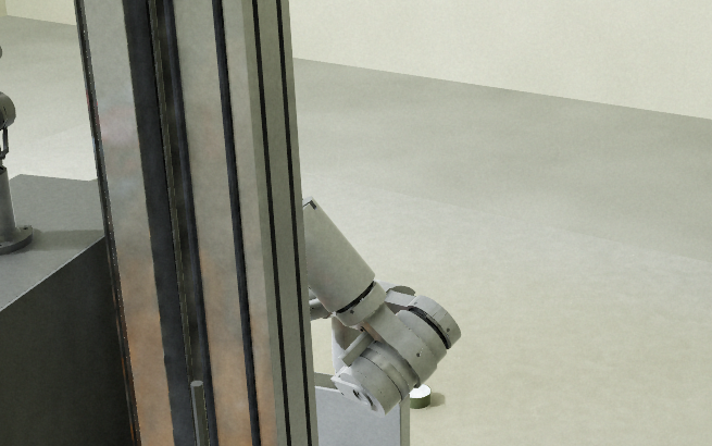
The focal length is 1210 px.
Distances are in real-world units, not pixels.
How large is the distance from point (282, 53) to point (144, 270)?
19.9 centimetres

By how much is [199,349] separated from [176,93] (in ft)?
0.70

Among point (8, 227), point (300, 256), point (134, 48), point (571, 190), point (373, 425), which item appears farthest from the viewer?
point (571, 190)

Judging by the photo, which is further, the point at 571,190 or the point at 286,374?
the point at 571,190

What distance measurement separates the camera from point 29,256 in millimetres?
1037

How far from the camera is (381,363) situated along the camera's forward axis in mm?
1438

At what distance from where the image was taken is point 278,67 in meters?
0.91

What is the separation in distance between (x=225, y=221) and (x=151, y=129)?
9.0 centimetres

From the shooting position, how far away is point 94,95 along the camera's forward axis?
888mm

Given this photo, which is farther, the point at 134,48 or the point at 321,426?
the point at 321,426

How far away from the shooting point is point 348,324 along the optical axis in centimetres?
145.2

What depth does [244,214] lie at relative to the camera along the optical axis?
913mm

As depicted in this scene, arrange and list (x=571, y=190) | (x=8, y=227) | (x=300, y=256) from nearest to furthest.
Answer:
(x=300, y=256) → (x=8, y=227) → (x=571, y=190)

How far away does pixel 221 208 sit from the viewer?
3.014 ft

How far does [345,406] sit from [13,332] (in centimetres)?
90.2

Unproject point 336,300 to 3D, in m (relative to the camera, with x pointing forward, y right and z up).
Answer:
(1.432, -0.023, -0.092)

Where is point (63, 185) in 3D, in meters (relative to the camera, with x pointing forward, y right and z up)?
(1.198, -0.294, 0.038)

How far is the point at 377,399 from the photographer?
4.686ft

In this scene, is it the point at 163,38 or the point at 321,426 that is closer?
the point at 163,38

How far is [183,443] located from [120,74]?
32.1 centimetres

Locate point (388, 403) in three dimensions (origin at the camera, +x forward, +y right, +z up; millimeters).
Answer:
(1439, 38, -213)

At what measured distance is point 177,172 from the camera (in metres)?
0.92

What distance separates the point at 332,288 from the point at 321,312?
0.28 meters
